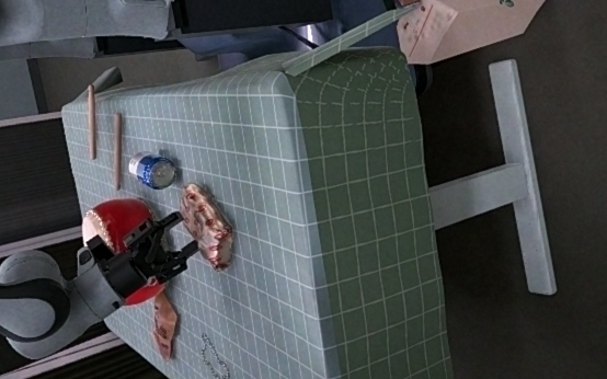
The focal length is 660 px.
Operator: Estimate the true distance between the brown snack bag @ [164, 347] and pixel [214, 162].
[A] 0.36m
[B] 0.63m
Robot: [B]
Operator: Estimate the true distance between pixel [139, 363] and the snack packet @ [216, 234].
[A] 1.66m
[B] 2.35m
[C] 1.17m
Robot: [C]
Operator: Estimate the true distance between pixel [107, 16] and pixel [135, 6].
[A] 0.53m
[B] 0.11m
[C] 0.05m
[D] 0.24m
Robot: [C]
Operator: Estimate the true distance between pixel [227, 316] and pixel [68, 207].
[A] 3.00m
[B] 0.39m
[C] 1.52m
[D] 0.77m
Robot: [C]
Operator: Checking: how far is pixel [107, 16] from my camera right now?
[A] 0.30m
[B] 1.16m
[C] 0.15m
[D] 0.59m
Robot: [B]
